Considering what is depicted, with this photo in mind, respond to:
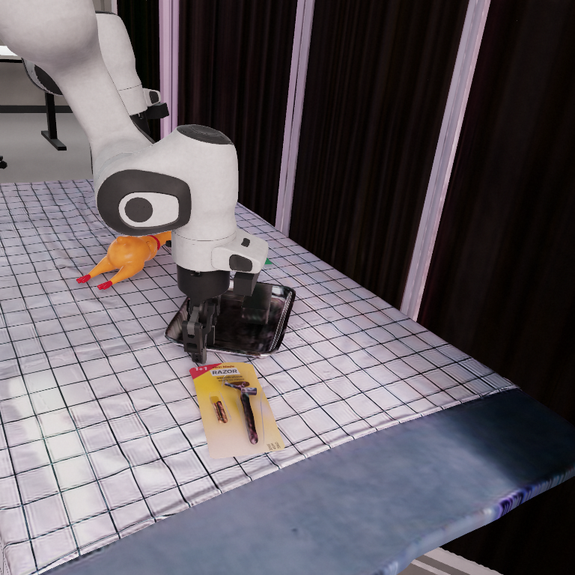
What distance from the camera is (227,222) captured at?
2.376ft

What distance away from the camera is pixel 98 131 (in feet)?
2.359

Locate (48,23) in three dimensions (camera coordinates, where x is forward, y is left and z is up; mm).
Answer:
(535, 230, 254)

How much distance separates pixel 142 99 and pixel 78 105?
37.3 centimetres

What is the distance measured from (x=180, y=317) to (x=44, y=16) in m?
0.506

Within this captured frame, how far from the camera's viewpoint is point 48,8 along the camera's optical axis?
52.7cm

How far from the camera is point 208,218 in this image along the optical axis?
2.311 ft

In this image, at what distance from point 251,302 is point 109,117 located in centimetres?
39.0

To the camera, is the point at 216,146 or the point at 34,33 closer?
the point at 34,33

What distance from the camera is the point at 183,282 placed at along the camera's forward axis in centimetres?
76.5

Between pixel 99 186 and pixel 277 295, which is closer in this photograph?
pixel 99 186

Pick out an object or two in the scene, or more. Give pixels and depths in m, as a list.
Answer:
- carded package (236, 423): 0.723 m
- rubber chicken (127, 258): 1.069 m
- black box (254, 314): 0.952 m

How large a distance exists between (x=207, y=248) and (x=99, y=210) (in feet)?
0.457

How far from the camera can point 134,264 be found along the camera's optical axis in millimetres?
1075

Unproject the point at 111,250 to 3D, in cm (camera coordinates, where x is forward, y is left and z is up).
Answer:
(107.5, 34.0, 7.2)

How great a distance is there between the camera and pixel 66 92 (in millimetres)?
678

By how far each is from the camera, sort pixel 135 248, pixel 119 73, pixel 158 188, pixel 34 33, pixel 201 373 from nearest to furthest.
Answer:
1. pixel 34 33
2. pixel 158 188
3. pixel 201 373
4. pixel 119 73
5. pixel 135 248

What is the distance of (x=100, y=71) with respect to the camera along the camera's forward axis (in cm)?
67.4
